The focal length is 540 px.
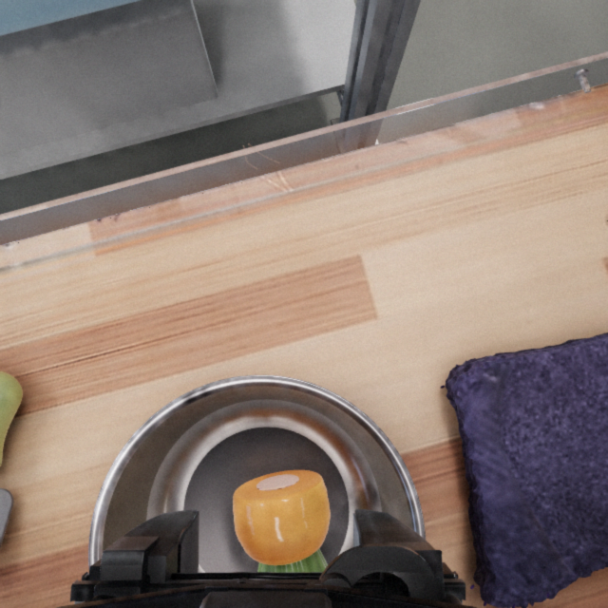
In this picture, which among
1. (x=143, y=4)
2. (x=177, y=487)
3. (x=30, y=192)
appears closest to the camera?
(x=177, y=487)

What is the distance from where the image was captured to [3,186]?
0.792 meters

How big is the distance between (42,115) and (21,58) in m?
0.092

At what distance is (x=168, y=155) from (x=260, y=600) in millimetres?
767

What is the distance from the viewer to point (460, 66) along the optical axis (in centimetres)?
82.0

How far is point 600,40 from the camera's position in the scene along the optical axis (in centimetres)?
82.6

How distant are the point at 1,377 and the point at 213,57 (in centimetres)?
50.0

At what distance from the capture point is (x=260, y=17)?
621mm

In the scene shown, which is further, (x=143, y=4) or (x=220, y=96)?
(x=220, y=96)

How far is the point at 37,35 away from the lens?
455 millimetres

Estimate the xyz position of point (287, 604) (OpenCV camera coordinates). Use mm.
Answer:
(-3, 62, 112)

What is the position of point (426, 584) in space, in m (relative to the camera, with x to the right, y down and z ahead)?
(0.029, 0.066, 0.127)

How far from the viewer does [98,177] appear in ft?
2.607

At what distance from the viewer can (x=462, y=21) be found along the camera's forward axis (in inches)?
32.66

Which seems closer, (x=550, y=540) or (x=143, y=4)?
(x=550, y=540)

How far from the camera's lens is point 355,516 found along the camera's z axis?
6.94 inches
